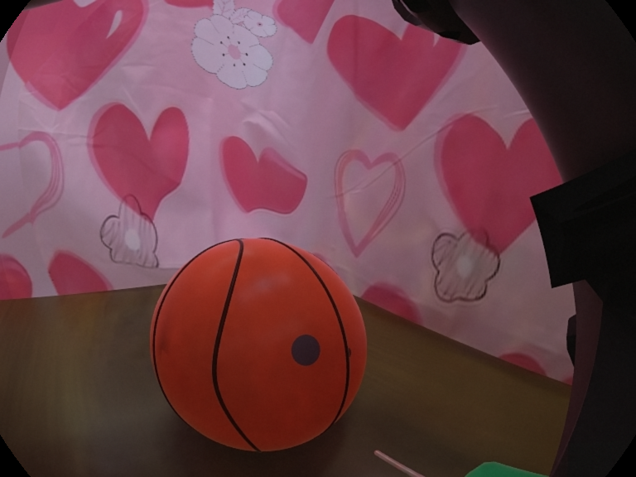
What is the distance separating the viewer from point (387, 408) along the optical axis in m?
0.166

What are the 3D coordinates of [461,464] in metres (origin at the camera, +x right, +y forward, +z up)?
(0.094, 0.102, -0.148)

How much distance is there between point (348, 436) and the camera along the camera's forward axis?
0.457ft

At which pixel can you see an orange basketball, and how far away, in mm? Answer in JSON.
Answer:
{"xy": [296, 331], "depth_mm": 93}

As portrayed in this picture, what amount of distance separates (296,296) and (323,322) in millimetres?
15

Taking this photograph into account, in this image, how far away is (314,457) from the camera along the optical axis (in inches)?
4.74

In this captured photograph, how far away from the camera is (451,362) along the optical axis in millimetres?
221

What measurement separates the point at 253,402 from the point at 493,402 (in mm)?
207

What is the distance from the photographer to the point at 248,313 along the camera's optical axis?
91 mm

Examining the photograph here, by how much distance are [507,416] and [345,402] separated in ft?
0.529

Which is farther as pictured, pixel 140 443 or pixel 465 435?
pixel 465 435

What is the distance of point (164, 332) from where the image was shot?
0.302 ft

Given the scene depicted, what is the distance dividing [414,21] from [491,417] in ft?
0.835

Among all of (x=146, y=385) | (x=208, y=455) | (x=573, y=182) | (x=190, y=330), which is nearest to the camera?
(x=573, y=182)

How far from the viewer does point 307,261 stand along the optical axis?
12.5 cm

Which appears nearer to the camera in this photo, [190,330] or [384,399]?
[190,330]

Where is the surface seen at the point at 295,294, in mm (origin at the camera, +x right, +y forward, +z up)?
(-9, 102, -23)

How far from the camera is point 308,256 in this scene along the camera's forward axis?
13.2cm
